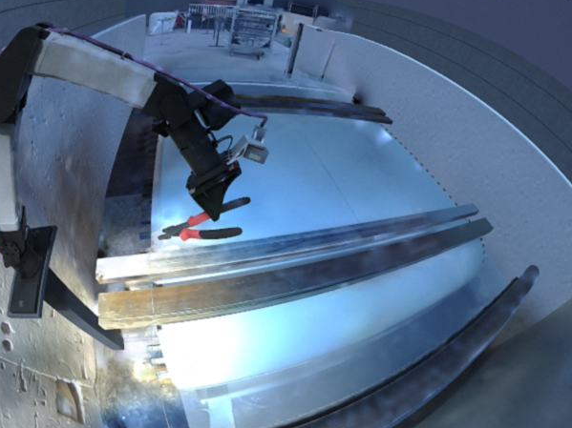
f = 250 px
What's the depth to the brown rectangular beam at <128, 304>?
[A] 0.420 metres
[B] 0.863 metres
[A]
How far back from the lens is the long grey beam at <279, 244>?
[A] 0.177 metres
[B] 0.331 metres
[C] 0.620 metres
[C]
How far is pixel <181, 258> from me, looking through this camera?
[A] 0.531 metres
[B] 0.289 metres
[A]
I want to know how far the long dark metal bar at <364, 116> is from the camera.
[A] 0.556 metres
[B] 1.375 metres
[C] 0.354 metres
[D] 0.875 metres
[B]
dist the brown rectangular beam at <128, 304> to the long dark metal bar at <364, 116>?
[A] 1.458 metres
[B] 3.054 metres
[A]
